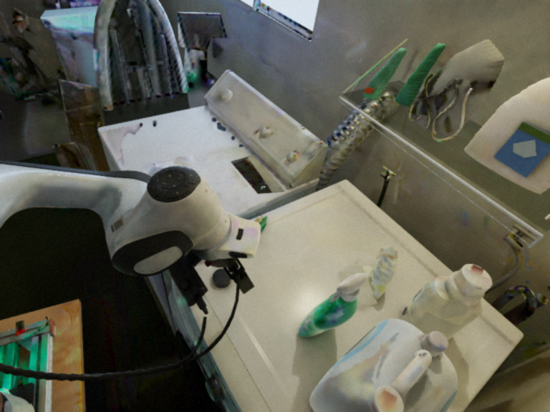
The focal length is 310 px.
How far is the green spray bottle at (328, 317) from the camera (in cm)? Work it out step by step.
True size ~ 5.7 cm
Endpoints: (319, 304), (335, 326)
Apparent size = sqrt((335 - 319)**2 + (326 - 304)**2) = 27 px
Distance from the camera = focal length * true size / apparent size = 310 * 5.7 / 27 = 65.4 cm
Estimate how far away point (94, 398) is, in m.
1.359
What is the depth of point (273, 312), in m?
0.767
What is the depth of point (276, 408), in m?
0.626
